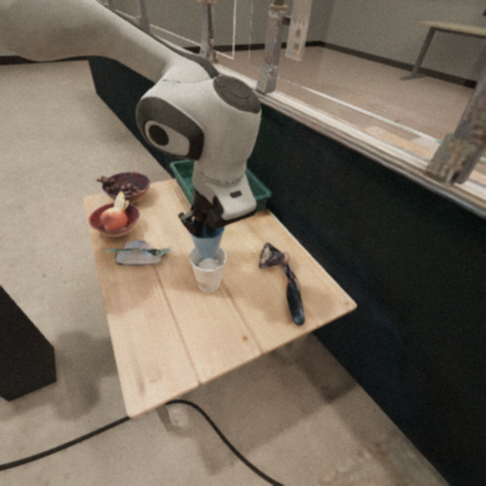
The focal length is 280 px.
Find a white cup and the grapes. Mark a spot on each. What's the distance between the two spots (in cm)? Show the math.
White cup: pixel (212, 281), depth: about 70.9 cm
Grapes: pixel (122, 188), depth: about 100.2 cm
Gap in the image plane: about 45.5 cm
Depth gap = 100.2 - 70.9 = 29.3 cm
Total distance = sqrt(gap in the image plane^2 + depth gap^2) = sqrt(45.5^2 + 29.3^2) = 54.1 cm
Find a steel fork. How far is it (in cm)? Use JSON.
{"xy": [155, 252], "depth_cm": 82.8}
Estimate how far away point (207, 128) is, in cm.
39.1
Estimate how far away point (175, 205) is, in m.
1.023
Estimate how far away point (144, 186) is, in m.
1.041
